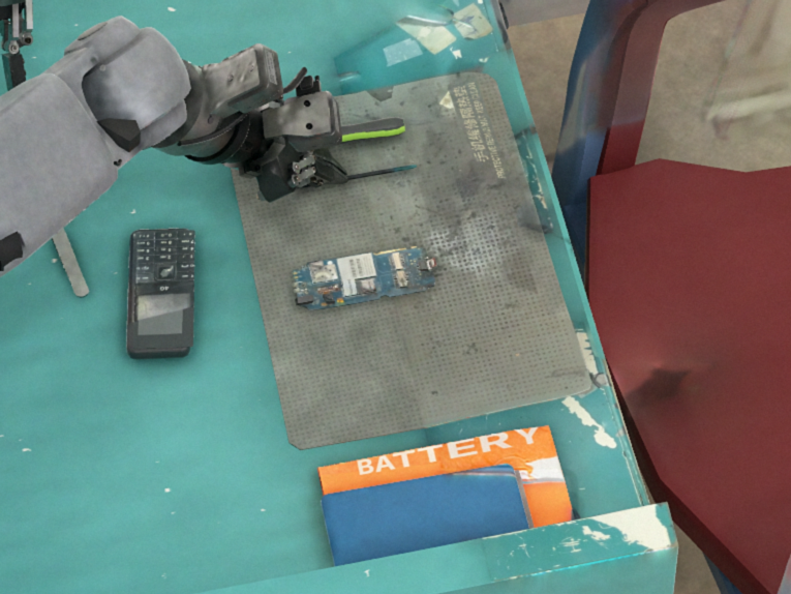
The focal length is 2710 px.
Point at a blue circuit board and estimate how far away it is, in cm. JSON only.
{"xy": [359, 276], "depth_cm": 231.7}
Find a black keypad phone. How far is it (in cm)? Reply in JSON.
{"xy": [162, 276], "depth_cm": 230.0}
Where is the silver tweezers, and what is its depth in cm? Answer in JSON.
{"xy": [68, 257], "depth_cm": 231.9}
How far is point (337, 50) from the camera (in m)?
2.450
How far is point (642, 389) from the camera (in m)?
2.672
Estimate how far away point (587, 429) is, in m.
2.249
